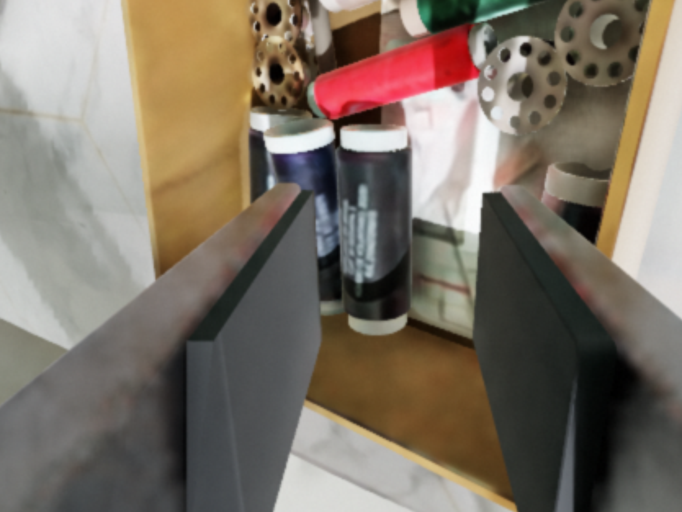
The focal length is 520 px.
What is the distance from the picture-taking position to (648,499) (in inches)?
1.27

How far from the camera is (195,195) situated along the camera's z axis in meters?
0.162

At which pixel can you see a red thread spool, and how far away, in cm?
(426, 58), 12.5 cm

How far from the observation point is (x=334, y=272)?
0.527 feet

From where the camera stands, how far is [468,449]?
0.117 meters

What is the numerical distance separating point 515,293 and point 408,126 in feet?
0.311

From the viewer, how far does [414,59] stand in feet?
0.417

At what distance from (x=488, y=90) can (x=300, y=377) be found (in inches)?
3.49

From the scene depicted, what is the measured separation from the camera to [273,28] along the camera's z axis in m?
0.156

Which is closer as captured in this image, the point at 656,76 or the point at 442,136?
the point at 656,76

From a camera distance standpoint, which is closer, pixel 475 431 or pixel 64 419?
pixel 64 419

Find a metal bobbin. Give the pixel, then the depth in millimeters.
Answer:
(604, 7), 99 millimeters

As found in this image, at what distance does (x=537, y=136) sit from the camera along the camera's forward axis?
4.83 inches

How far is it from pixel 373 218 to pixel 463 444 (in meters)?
0.061

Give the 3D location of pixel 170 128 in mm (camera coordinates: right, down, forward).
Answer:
(-45, -34, 151)

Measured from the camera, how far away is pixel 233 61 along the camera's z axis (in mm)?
160

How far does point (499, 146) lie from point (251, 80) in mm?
81

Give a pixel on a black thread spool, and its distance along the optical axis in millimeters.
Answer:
(372, 203), 139 millimeters

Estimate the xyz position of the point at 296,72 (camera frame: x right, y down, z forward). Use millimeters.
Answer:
(-13, -55, 161)

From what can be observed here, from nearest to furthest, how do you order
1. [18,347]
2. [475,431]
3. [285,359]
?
[285,359] → [475,431] → [18,347]
